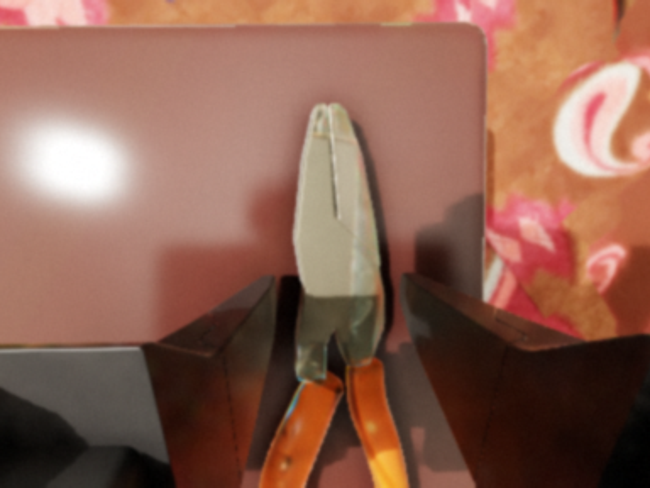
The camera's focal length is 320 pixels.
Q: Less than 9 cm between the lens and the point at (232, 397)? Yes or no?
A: Yes.
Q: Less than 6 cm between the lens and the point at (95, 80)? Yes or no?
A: No.
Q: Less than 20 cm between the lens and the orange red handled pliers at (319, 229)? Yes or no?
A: Yes.
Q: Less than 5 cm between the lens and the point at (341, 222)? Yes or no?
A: No.
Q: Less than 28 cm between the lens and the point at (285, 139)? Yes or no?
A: Yes.
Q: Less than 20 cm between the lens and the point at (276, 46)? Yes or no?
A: Yes.
